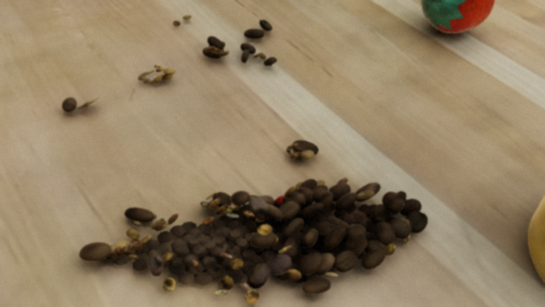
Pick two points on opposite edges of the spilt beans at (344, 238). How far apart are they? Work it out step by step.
Actual span ≈ 2.1 cm
Opposite edges: (331, 215), (357, 261)
Span in the image = √((357 - 331)² + (261 - 215)²) = 53 px
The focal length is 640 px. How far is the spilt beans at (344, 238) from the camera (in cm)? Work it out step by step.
Distance = focal length · actual span / span in the image = 640 · 2.1 / 53 = 25.4 cm
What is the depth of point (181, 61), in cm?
35.2
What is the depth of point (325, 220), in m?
0.259
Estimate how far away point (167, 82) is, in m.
0.335
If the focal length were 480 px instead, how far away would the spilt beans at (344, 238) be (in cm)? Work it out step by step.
Distance = focal length · actual span / span in the image = 480 · 2.1 / 53 = 19.0 cm
